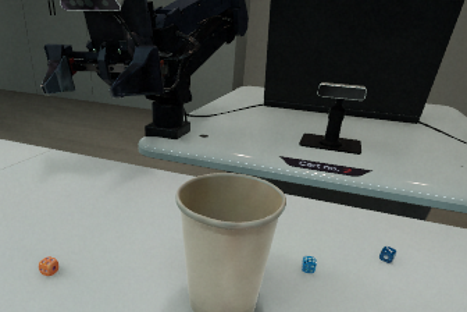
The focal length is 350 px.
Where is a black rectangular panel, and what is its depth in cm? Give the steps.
Pixel: (416, 32)
Edge pixels: (267, 48), (441, 61)
Span in the image = √((441 - 267)² + (61 - 48)²) = 174 px
True span ≈ 37.9 cm
Distance = focal length × true span / span in the image = 350 × 37.9 / 174 = 76.2 cm
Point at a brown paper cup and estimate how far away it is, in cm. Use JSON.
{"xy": [230, 217], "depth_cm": 28.7}
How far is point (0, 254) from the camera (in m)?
0.33
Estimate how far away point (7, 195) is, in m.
0.43
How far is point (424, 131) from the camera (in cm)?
79.9
